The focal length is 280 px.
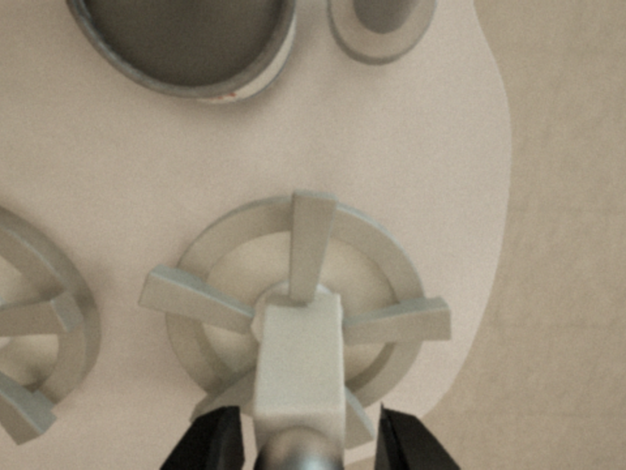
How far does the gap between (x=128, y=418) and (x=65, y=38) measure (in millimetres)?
200

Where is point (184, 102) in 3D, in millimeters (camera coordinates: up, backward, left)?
(55, -117, 53)

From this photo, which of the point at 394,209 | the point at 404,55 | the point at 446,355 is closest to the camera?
the point at 404,55

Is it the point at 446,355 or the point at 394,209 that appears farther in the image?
the point at 446,355

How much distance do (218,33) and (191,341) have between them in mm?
132

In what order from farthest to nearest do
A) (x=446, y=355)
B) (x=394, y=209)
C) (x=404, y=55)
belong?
1. (x=446, y=355)
2. (x=394, y=209)
3. (x=404, y=55)

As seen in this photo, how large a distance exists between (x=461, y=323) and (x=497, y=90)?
11.2cm

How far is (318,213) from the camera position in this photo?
0.355 ft

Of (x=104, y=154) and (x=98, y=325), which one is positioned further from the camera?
(x=98, y=325)

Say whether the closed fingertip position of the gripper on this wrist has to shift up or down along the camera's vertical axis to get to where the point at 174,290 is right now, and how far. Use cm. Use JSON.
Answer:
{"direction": "up", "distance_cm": 4.0}

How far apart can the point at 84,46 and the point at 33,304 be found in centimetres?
10.9

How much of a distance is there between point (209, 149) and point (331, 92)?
58mm

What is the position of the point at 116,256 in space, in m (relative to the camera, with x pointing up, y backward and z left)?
(-0.011, -0.139, 0.096)

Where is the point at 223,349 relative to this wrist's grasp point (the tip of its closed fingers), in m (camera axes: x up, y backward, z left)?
(0.000, -0.062, 0.047)

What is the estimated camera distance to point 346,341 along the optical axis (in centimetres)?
12.9

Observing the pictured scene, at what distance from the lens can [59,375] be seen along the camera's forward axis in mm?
149

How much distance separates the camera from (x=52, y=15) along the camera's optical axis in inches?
4.23

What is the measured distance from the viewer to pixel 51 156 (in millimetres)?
124

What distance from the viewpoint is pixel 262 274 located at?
0.457 feet

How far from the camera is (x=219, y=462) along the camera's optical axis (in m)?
0.071

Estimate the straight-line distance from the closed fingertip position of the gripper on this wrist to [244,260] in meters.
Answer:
0.075

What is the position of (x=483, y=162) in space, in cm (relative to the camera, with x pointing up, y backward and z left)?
(3.2, -12.5, -7.6)

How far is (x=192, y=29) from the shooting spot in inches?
3.32

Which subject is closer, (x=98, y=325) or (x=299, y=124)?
(x=299, y=124)

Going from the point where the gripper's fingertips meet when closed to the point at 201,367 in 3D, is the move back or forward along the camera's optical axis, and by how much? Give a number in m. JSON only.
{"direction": "forward", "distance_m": 0.055}

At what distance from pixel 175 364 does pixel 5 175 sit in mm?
121

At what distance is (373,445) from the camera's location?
181mm
